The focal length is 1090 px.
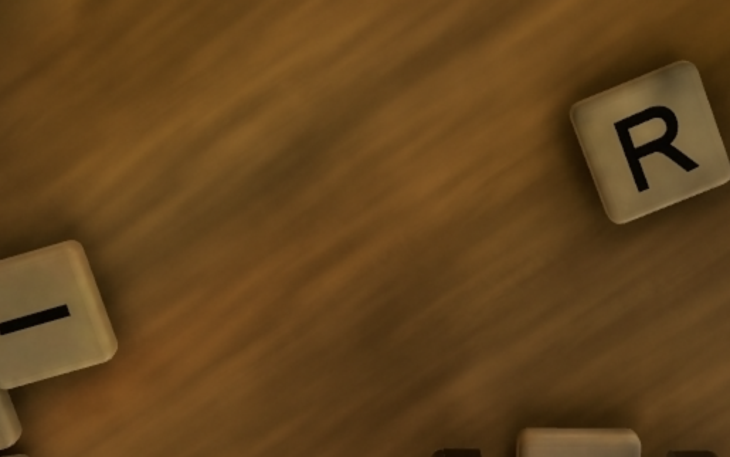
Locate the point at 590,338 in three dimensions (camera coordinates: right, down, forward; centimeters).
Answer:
(3.5, 1.7, 16.9)

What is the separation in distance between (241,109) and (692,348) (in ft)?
0.257

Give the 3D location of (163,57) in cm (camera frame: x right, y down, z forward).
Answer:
(-2.9, -2.5, 16.1)

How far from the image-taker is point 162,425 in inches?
6.83

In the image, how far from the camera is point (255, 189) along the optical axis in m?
0.165

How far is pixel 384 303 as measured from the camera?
168 mm

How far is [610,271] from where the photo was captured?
0.167 meters

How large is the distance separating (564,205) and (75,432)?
0.084 metres

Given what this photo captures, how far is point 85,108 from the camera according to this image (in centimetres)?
16.3

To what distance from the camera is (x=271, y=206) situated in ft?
0.543

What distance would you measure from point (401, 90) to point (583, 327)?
46 mm

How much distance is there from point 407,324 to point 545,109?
39mm

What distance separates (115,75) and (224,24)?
18mm

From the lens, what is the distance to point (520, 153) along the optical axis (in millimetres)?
163

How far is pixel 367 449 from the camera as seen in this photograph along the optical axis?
0.174 m

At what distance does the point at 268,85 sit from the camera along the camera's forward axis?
0.161 m

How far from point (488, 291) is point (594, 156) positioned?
0.087ft

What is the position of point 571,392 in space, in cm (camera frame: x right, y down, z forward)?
(3.3, 2.6, 17.1)
